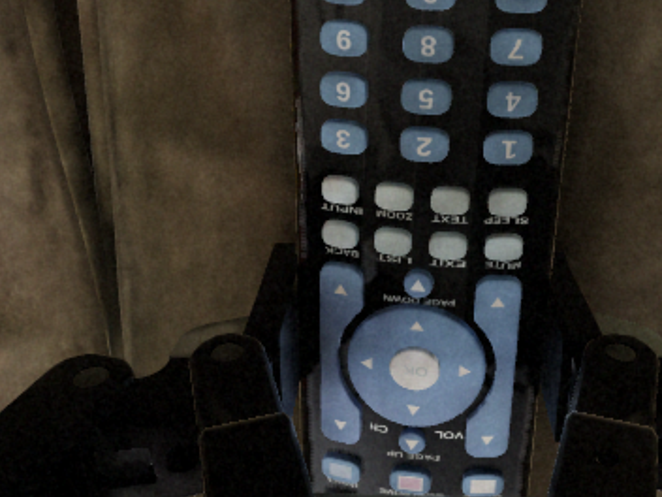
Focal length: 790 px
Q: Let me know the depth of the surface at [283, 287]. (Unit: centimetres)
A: ~14.9 cm
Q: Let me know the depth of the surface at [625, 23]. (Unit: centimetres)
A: ~13.7 cm
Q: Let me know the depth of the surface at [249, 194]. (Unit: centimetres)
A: ~16.9 cm
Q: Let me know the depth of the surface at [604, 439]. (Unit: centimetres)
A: ~9.8 cm
